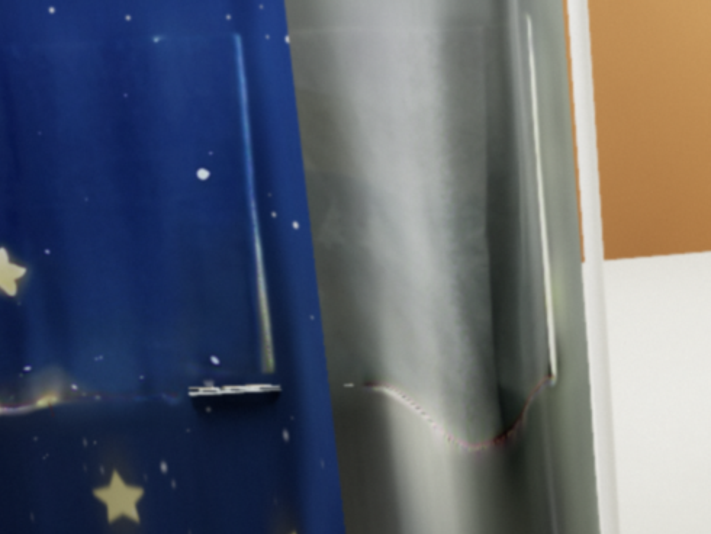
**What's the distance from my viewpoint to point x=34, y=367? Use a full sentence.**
The range from the camera to point x=34, y=367 is 2.02 metres.

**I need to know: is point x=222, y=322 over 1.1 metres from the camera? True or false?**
True

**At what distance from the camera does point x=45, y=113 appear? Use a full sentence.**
Along the camera's viewing axis, point x=45, y=113 is 1.92 metres out.

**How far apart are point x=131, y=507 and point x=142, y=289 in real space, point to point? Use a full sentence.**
The distance of point x=131, y=507 from point x=142, y=289 is about 0.34 metres.

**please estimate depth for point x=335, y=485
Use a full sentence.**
From where the picture was taken, point x=335, y=485 is about 1.95 metres away.

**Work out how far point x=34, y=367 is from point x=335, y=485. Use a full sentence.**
Taking depth into account, point x=34, y=367 and point x=335, y=485 are 0.48 metres apart.

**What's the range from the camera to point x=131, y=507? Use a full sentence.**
From the lens, point x=131, y=507 is about 2.05 metres away.

